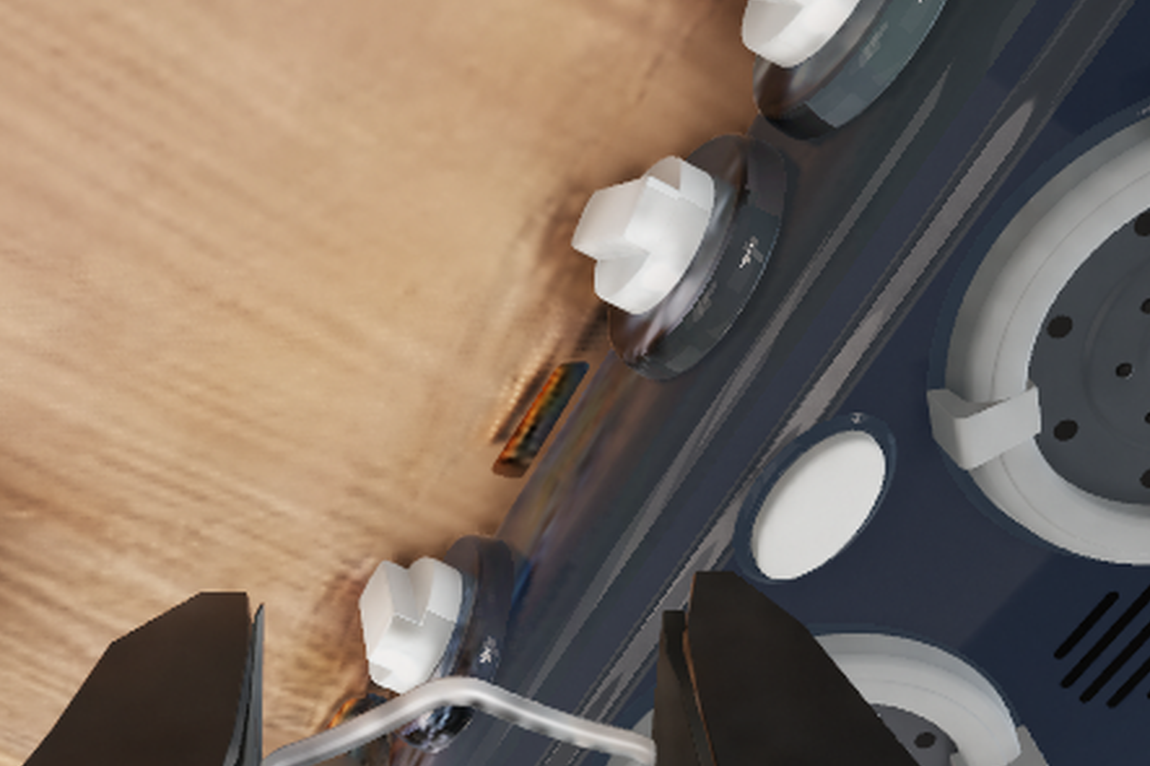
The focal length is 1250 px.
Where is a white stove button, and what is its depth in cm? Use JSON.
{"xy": [819, 502], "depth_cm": 20.4}
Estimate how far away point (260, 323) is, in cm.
23.9
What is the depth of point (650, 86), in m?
0.221
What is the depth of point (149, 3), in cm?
21.2
